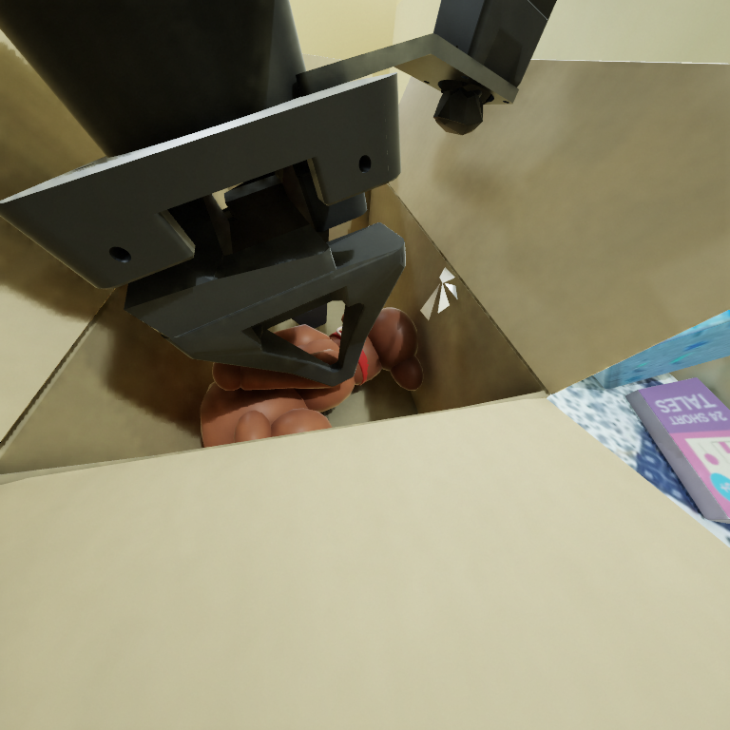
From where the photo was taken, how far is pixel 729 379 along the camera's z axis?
1.099 feet

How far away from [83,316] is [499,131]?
0.179 metres

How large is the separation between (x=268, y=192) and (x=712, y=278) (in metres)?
0.142

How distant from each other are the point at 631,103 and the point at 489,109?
0.067 metres

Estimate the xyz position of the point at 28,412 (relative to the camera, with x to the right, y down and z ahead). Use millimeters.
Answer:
(-83, 12, 54)

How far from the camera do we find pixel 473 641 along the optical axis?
31 millimetres

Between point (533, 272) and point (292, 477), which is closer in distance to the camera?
point (292, 477)

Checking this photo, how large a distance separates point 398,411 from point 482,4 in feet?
0.580

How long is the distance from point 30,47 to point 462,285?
126 millimetres

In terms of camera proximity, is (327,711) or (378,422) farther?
(378,422)

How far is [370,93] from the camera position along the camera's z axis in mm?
35

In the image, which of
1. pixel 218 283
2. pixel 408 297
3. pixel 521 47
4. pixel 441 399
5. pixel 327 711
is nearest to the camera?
pixel 327 711

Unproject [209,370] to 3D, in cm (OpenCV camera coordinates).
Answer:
(-10.0, 0.3, 14.2)

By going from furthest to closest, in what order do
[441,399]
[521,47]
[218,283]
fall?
[441,399]
[521,47]
[218,283]

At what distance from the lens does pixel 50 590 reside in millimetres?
34

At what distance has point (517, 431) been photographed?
0.061 metres

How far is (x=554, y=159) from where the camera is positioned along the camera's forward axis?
0.080m

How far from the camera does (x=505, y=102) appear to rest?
79 millimetres

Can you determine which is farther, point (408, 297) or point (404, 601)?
point (408, 297)

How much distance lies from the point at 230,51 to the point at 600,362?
0.359 ft

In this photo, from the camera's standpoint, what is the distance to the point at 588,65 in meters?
0.075

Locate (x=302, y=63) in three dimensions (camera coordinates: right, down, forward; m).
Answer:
(-0.015, -0.074, 0.054)

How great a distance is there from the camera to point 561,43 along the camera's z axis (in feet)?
1.900
